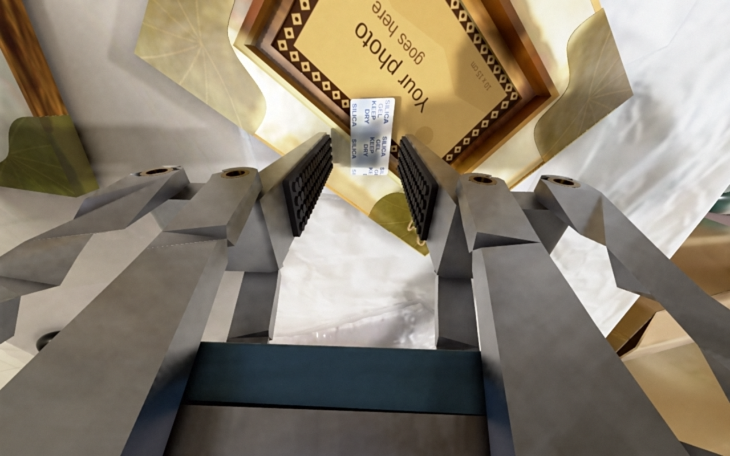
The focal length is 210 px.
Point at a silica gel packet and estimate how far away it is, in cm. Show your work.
Location: (372, 112)
Edges: (350, 136), (391, 136)
Size in the image = 391 − 350 = 41 px
Actual size ≈ 2.5 cm
Depth = focal length × actual size / size in the image = 210 × 2.5 / 41 = 12.8 cm
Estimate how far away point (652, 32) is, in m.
0.140
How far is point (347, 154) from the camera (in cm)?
14.3
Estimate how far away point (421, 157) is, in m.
0.082
